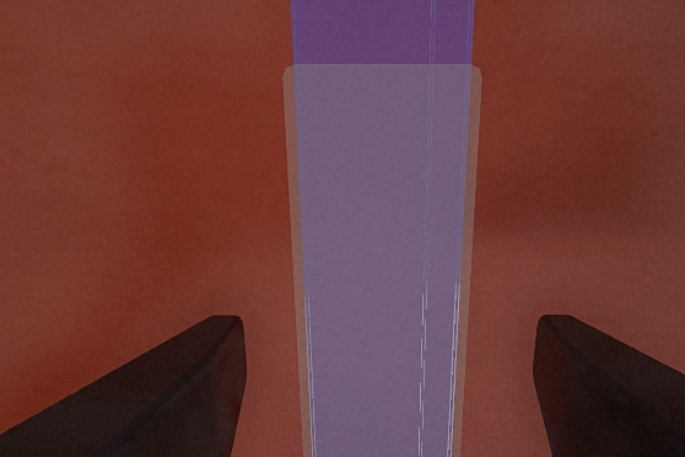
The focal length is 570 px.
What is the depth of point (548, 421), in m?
0.074
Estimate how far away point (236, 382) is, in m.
0.075
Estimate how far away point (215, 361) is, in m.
0.065
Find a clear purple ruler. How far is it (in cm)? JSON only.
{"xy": [373, 70], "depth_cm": 9.1}
